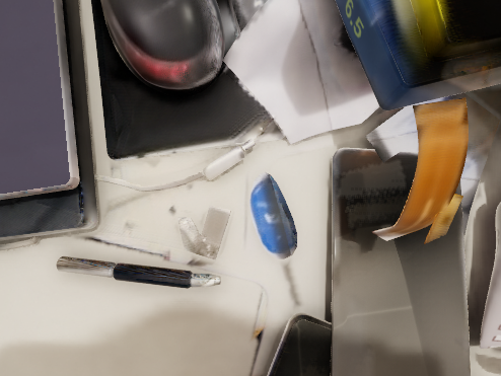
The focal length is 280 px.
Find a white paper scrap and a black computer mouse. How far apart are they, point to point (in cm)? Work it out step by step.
White paper scrap: at (333, 81), depth: about 13.9 cm
Black computer mouse: at (153, 32), depth: about 12.5 cm
Offset across the image: about 8.6 cm
Depth offset = 13.9 - 12.5 = 1.4 cm
Straight-line distance = sqrt(offset across the image^2 + depth offset^2) = sqrt(8.6^2 + 1.4^2) = 8.7 cm
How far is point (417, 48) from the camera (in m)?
0.095
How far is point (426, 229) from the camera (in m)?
0.138
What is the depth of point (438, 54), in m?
0.092
